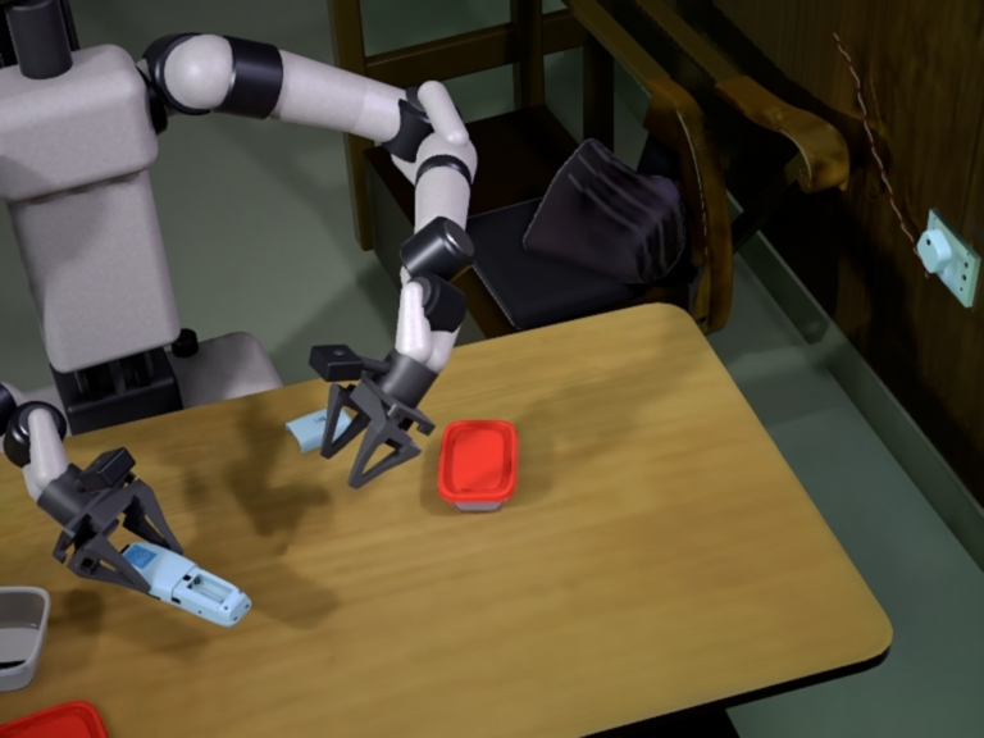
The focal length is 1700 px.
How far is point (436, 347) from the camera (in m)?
1.763
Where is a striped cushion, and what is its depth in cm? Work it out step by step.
Position in the image: (572, 255)
Edge pixels: (492, 295), (669, 179)
Span in the image = √((669 - 492)² + (295 - 179)²) = 212 px
Physical span ≈ 31.8 cm
Depth = focal length · physical span / span in the image = 1700 · 31.8 / 212 = 255.0 cm
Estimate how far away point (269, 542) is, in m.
1.884
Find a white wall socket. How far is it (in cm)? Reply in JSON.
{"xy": [955, 268], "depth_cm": 227.8}
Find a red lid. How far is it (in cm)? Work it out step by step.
Position in the image: (478, 463)
Edge pixels: (439, 461), (517, 461)
Span in the image = 517 - 439 = 78 px
Physical span ≈ 8.7 cm
Depth = focal length · physical span / span in the image = 1700 · 8.7 / 78 = 189.6 cm
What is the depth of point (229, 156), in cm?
331.7
